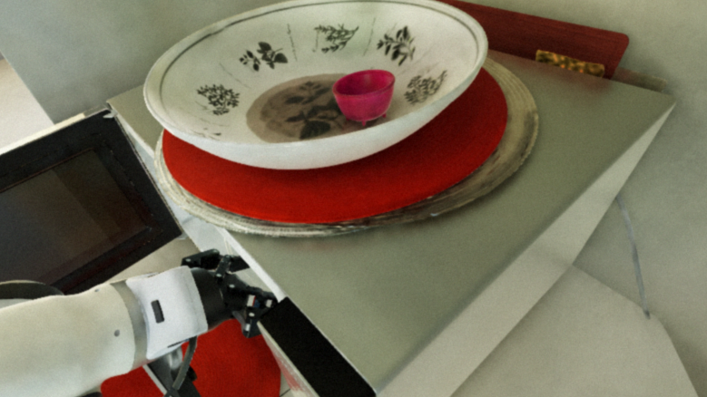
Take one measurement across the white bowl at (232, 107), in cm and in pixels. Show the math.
Actual span ≈ 30.6 cm
Edges: (150, 112), (487, 51)
Span in the image = sqrt((487 - 150)^2 + (112 - 51)^2) = 342 px
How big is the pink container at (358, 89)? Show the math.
Actual span ≈ 5.4 cm
Edges: (338, 106), (393, 85)
Span in the image = sqrt((393 - 338)^2 + (106 - 85)^2) = 59 px
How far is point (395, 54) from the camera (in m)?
0.433
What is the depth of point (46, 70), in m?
0.528
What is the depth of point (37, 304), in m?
0.294
